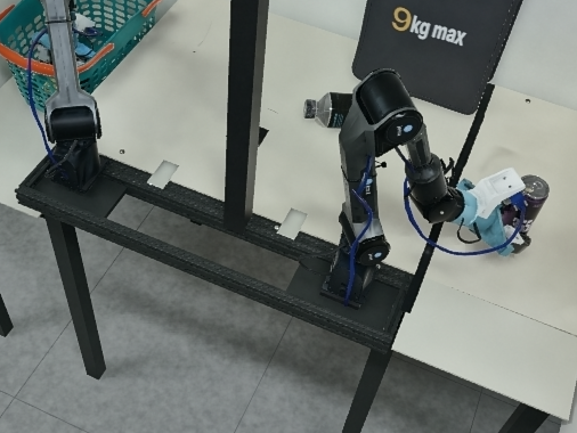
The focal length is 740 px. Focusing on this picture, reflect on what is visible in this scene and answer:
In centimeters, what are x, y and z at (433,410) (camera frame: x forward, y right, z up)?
(212.7, 41.8, -55.9)

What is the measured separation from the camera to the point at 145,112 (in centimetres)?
157.2

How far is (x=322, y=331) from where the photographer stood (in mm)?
2265

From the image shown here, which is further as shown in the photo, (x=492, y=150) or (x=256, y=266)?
(x=256, y=266)

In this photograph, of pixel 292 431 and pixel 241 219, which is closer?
pixel 241 219

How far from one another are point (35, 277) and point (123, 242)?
3.428ft

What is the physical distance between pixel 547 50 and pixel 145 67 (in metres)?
0.878

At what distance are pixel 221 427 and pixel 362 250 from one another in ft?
3.367

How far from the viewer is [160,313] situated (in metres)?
2.251

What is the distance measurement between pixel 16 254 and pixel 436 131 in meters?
1.431

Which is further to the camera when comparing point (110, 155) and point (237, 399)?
point (237, 399)

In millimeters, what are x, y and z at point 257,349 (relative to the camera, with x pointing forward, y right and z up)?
(2203, -94, -398)

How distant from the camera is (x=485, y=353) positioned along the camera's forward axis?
126.4cm

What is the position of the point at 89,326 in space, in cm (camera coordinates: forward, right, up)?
(188.8, -51.5, -28.5)

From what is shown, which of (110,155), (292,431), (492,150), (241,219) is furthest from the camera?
(292,431)

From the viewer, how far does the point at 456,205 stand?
1.225 meters

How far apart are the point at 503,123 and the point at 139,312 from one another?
121.2 cm

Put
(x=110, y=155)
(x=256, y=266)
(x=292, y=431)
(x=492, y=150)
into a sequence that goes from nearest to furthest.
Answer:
(x=110, y=155)
(x=492, y=150)
(x=292, y=431)
(x=256, y=266)

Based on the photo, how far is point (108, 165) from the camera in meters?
1.470

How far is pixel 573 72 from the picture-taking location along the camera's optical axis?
163.1 centimetres

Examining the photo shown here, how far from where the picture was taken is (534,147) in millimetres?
1604

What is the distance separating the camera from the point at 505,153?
1585 millimetres

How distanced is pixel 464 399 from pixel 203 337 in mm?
789
